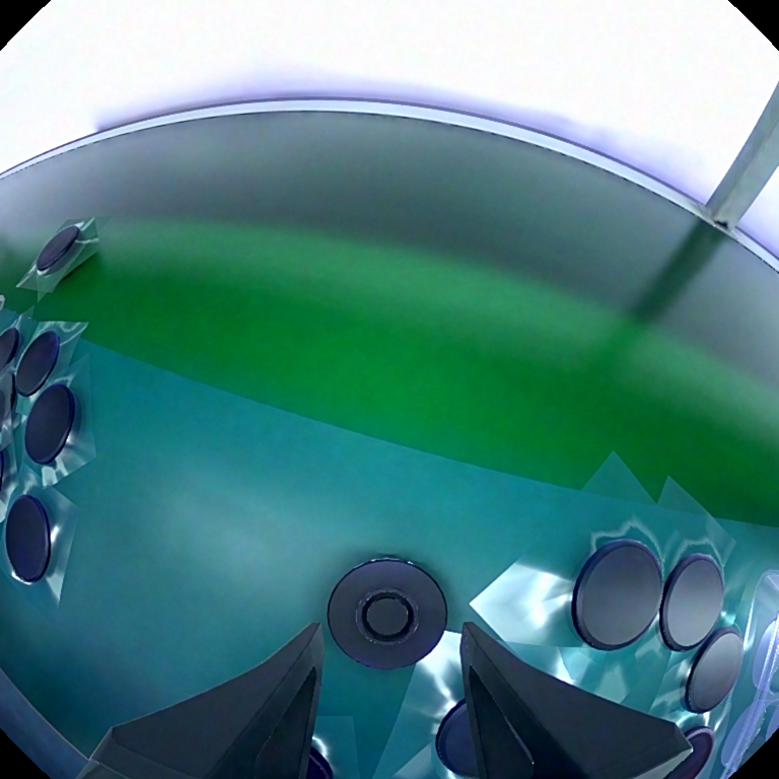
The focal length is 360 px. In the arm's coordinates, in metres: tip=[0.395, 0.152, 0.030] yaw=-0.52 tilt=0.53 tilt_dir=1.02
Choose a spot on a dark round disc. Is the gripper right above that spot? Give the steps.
Dark round disc: at (37, 518)
Going straight down, the gripper lands at: (389, 611)
Error right in the image: about -0.234 m
Error up in the image: about 0.014 m
Image right, in the arm's axes = (cos(yaw), sin(yaw)) = (cos(-0.52), sin(-0.52)) = (0.868, -0.497)
Image up, in the arm's axes = (-sin(yaw), cos(yaw)) = (0.497, 0.868)
Move = error right * image right + error up * image up = -0.234 * (0.868, -0.497) + 0.014 * (0.497, 0.868) = (-0.196, 0.128) m
Goal = tip + move = (0.395, 0.152) + (-0.196, 0.128) = (0.199, 0.280) m
Distance to move = sqrt((-0.196)^2 + 0.128^2) = 0.234 m
Lined up (within 0.02 m)? 0.234 >= 0.02, so no
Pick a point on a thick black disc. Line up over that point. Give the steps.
Thick black disc: at (371, 610)
Going straight down, the gripper lands at: (389, 611)
Error right in the image: about -0.008 m
Error up in the image: about 0.001 m
Image right, in the arm's axes = (cos(yaw), sin(yaw)) = (cos(-0.52), sin(-0.52)) = (0.868, -0.497)
Image up, in the arm's axes = (-sin(yaw), cos(yaw)) = (0.497, 0.868)
Move = error right * image right + error up * image up = -0.008 * (0.868, -0.497) + 0.001 * (0.497, 0.868) = (-0.006, 0.005) m
Goal = tip + move = (0.395, 0.152) + (-0.006, 0.005) = (0.389, 0.157) m
Distance to move = sqrt((-0.006)^2 + 0.005^2) = 0.008 m
Lined up before the move (within 0.02 m)? 0.008 < 0.02, so yes
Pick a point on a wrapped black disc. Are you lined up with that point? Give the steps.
Wrapped black disc: at (578, 594)
Going straight down, the gripper lands at: (389, 611)
Error right in the image: about 0.094 m
Error up in the image: about -0.001 m
Image right, in the arm's axes = (cos(yaw), sin(yaw)) = (cos(-0.52), sin(-0.52)) = (0.868, -0.497)
Image up, in the arm's axes = (-sin(yaw), cos(yaw)) = (0.497, 0.868)
Move = error right * image right + error up * image up = 0.094 * (0.868, -0.497) + (-0.001) * (0.497, 0.868) = (0.081, -0.048) m
Goal = tip + move = (0.395, 0.152) + (0.081, -0.048) = (0.476, 0.104) m
Distance to move = sqrt(0.081^2 + (-0.048)^2) = 0.094 m
Lined up (within 0.02 m)? 0.094 >= 0.02, so no
